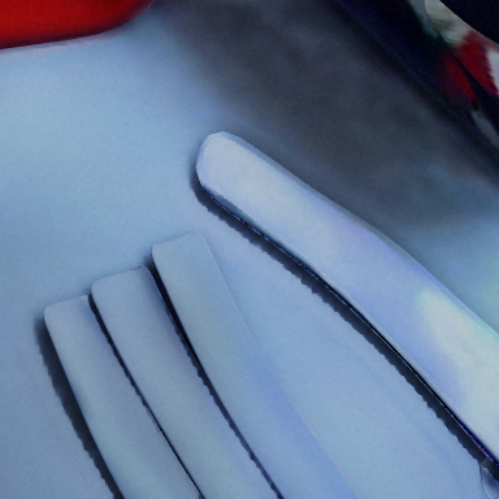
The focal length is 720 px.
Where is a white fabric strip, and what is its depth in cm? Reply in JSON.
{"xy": [138, 458], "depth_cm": 41.5}
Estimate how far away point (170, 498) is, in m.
0.409
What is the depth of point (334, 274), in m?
0.475
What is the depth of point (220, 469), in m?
0.420
